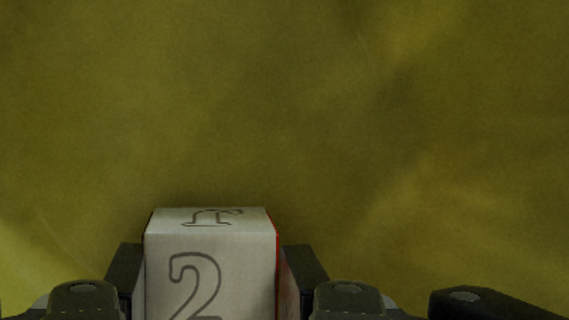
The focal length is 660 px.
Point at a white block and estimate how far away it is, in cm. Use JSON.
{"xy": [208, 251], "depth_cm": 14.9}
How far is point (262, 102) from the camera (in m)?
0.177
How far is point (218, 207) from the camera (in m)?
0.178
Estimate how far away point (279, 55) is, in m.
0.175
